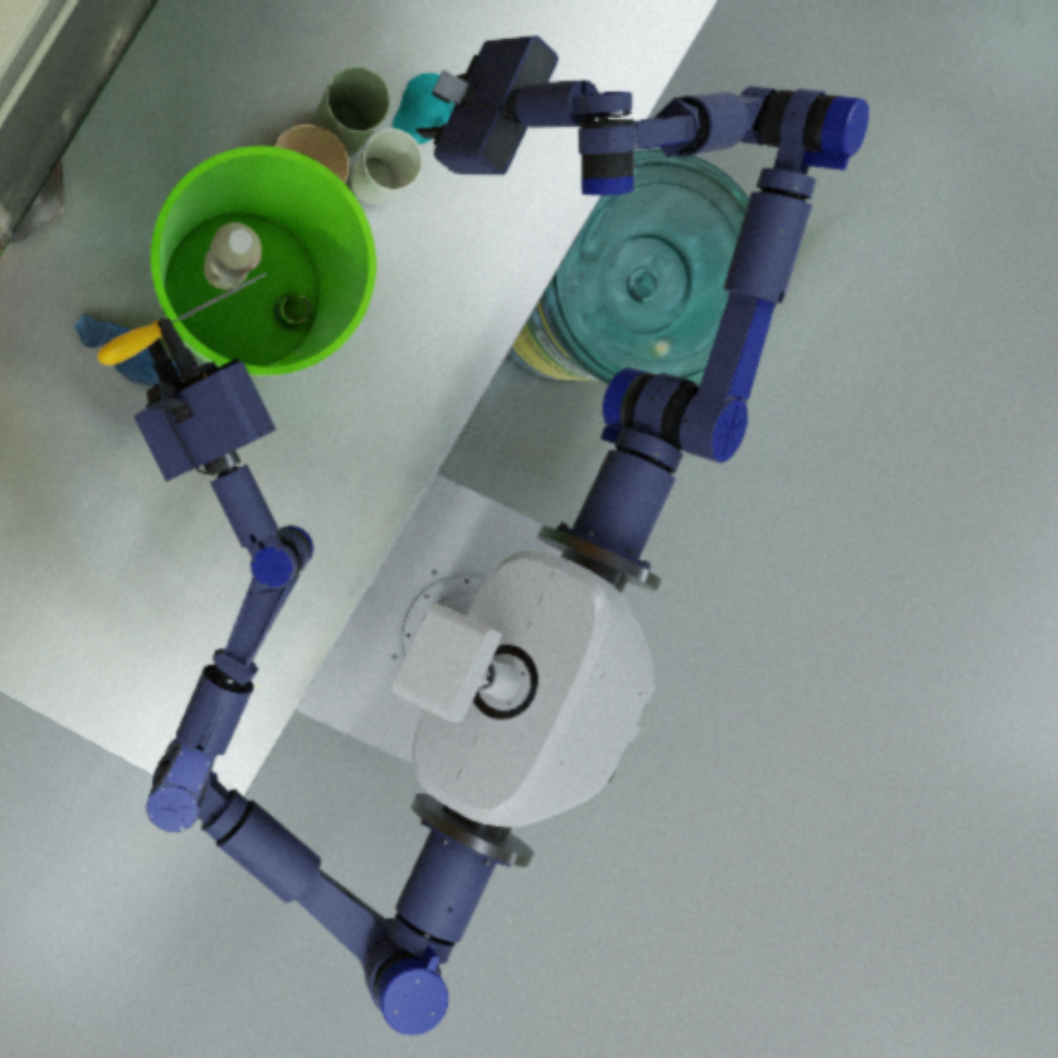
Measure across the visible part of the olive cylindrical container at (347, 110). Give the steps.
True size ≈ 10.2 cm
Edges: (330, 131), (379, 75)
Size in the image = √((379 − 330)² + (131 − 75)²) = 74 px
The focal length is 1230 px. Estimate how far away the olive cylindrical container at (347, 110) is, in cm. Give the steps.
Depth = focal length × true size / size in the image = 1230 × 10.2 / 74 = 169.5 cm
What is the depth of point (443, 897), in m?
1.53
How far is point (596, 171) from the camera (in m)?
1.25
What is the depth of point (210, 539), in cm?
190.4
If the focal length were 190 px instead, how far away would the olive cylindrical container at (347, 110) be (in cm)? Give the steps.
Depth = focal length × true size / size in the image = 190 × 10.2 / 74 = 26.2 cm
